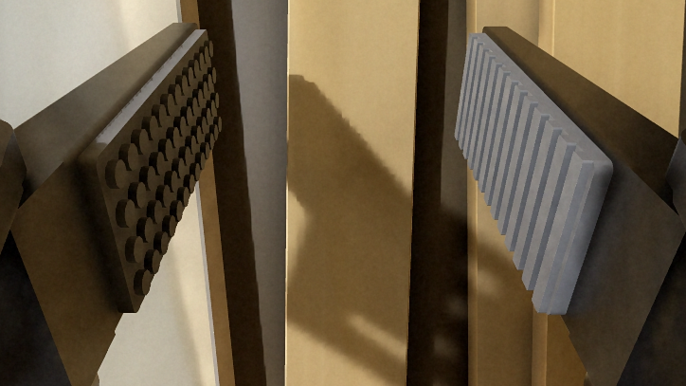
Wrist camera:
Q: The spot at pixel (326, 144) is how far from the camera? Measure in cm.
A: 13.1
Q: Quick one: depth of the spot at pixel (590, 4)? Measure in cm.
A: 12.8
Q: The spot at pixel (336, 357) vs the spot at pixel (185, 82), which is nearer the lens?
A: spot at pixel (185, 82)
